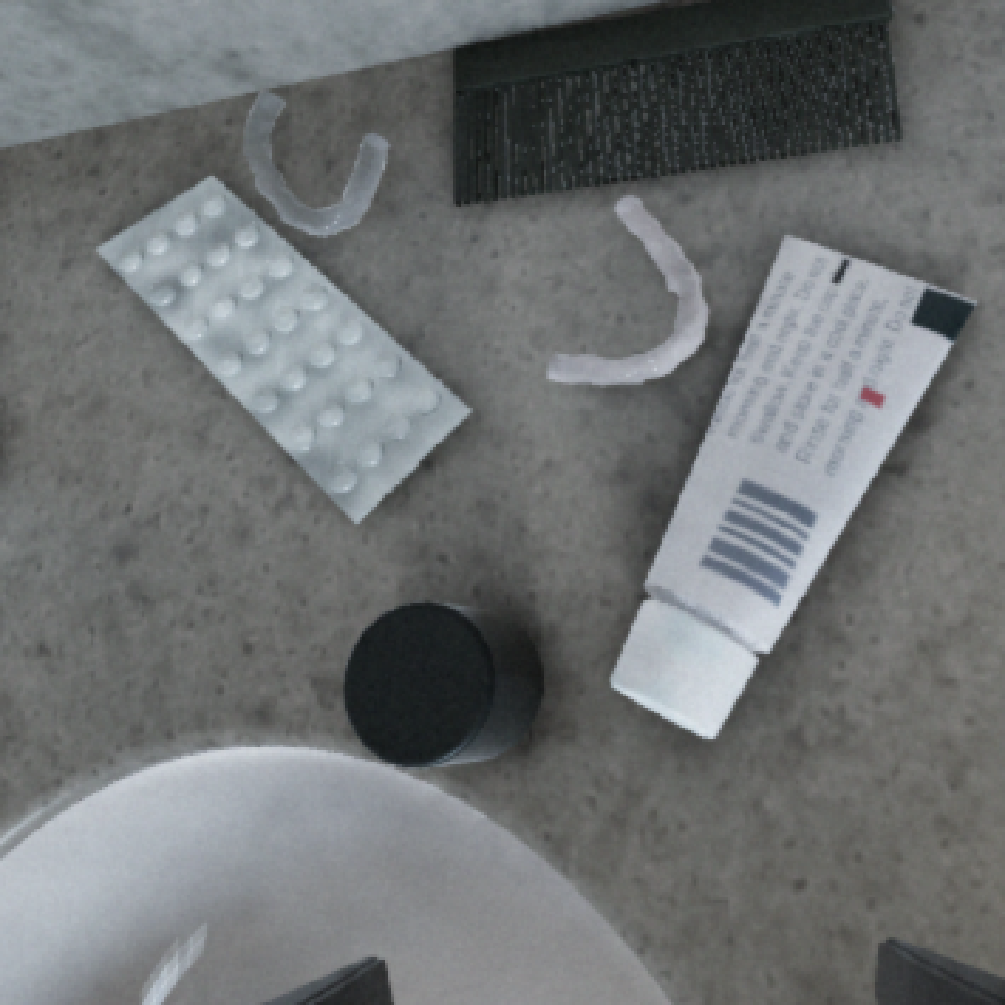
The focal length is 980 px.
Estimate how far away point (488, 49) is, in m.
0.341
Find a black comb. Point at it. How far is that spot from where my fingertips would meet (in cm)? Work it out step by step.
Where the fingertips would meet: pixel (631, 972), depth ~ 14.7 cm
Black comb: pixel (644, 41), depth ~ 32.8 cm
Ahead = object depth - fingertip depth = 32.8 - 14.7 = 18.1 cm
Right of the fingertips ~ 0.8 cm
Down from the fingertips ~ -21.0 cm
Total distance = sqrt(ahead**2 + right**2 + down**2) = sqrt(18.1**2 + 0.8**2 + (-21.0)**2) = 27.7 cm
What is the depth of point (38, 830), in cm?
32.1
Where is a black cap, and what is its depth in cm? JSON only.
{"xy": [460, 700], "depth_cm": 24.5}
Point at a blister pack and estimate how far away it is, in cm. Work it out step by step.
Position in the image: (168, 259)
Edges: (228, 387), (332, 283)
Size in pixels = sqrt((332 - 228)**2 + (387 - 283)**2) = 147 px
Physical size ~ 5.0 cm
Depth = focal length * physical size / size in pixels = 980 * 5.0 / 147 = 33.3 cm
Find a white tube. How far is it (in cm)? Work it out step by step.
Position in the image: (745, 539)
Edges: (713, 415), (871, 478)
Size in pixels = sqrt((871 - 713)**2 + (478 - 415)**2) = 170 px
Physical size ~ 4.6 cm
Depth = focal length * physical size / size in pixels = 980 * 4.6 / 170 = 26.5 cm
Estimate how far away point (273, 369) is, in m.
0.330
